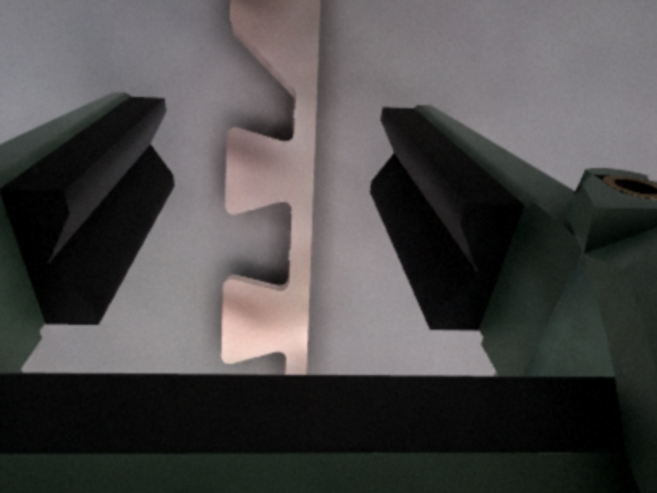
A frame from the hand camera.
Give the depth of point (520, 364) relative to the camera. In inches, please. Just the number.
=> 2.1
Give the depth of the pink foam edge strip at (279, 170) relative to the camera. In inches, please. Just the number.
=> 4.9
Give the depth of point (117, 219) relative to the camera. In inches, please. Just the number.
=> 2.7
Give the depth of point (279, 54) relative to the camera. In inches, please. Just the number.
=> 4.8
